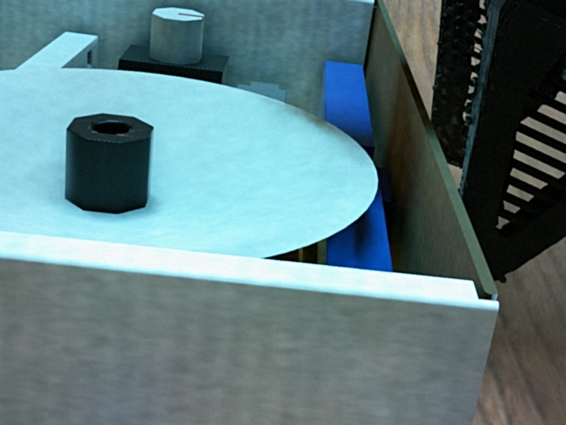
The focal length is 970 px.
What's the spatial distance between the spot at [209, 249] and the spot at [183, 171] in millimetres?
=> Approximately 73 mm.
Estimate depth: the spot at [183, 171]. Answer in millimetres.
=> Approximately 270 mm.
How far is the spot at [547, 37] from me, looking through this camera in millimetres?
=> Approximately 224 mm.
